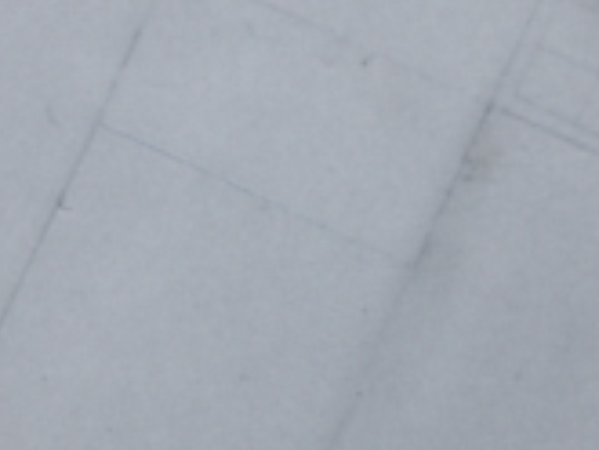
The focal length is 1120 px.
What's the straight distance from the point at (219,70) over to the point at (139,408)?
A: 4.8 inches
B: 2.3 inches
Answer:
A
What distance is the point at (491,415) from the camera at?
A: 8.0 inches
B: 4.3 inches
C: 14.8 inches
Answer:
C
the depth at the point at (441,324)?
A: 15.1 inches
B: 7.5 inches
C: 10.6 inches
D: 5.3 inches
Answer:
A
Does the point at (568,215) fall at a range of less than 11 inches from the camera?
A: Yes
B: No
Answer:
B
Range to the point at (219,70)?
A: 16.0 inches
B: 9.1 inches
Answer:
A
what is distance of the point at (186,255) to the camera
A: 23.8 inches
B: 15.8 inches
C: 35.8 inches
Answer:
B
Is distance camera to the point at (139,408) smaller than 7 inches?
A: Yes
B: No
Answer:
B
In this image, is the point at (19,357) over 20 inches away from the camera?
A: No
B: Yes
Answer:
A
